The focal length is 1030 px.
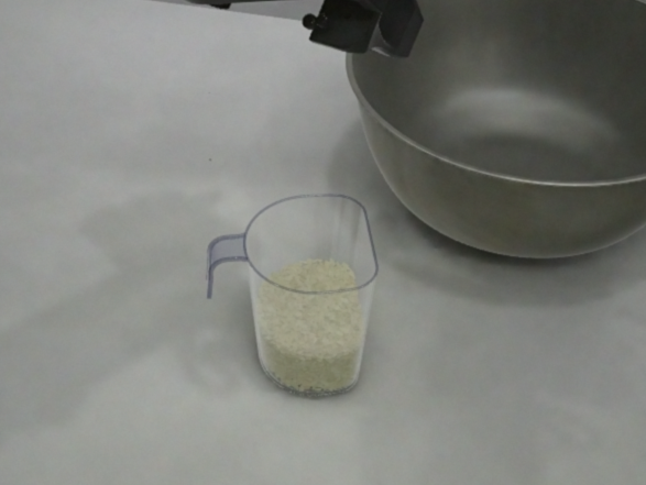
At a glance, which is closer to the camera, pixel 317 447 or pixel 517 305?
pixel 317 447

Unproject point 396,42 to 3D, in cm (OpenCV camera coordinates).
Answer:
(3.2, -8.8, 45.2)

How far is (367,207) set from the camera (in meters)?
0.631

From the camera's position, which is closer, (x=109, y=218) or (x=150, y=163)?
(x=109, y=218)

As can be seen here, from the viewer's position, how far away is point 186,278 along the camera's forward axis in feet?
1.909

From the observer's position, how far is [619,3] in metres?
0.651

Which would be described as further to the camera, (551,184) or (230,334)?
(230,334)

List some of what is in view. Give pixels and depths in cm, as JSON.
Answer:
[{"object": "clear container", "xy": [326, 346], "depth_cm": 49.2}]

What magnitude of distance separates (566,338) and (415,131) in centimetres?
18.3

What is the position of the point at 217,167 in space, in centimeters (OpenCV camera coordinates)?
(-6.7, -4.8, 65.8)

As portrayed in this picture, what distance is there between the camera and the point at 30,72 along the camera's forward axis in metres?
0.736

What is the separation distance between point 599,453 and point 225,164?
29.6 centimetres

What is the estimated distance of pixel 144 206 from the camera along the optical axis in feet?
2.061

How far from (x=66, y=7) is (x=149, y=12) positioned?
0.216 feet

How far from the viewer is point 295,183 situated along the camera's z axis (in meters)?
0.647

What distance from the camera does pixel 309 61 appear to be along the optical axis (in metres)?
0.753

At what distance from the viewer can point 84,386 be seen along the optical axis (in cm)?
52.2

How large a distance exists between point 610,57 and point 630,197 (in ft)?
0.570
